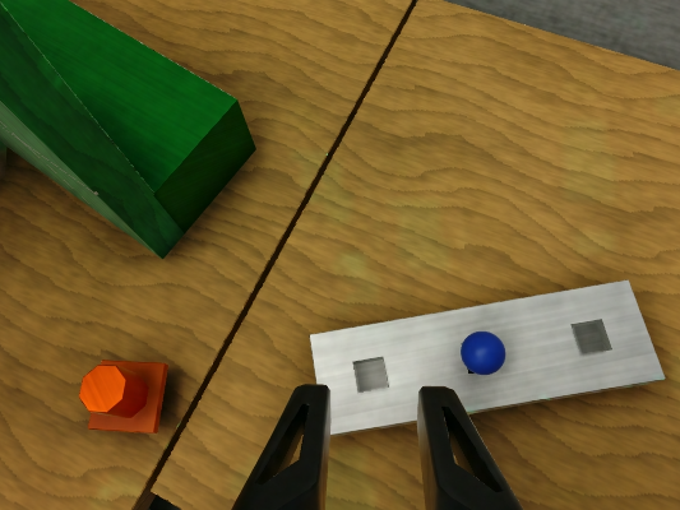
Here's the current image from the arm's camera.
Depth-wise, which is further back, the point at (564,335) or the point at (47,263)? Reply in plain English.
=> The point at (47,263) is further.
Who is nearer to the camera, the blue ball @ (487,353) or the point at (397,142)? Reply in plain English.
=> the blue ball @ (487,353)
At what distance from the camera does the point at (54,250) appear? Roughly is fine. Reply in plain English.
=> Somewhere near 16cm.
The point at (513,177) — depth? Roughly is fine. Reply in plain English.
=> Roughly 16cm from the viewpoint.
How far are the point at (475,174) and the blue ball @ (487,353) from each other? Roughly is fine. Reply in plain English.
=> 6cm
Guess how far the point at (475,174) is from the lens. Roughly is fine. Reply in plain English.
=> 16cm, roughly.
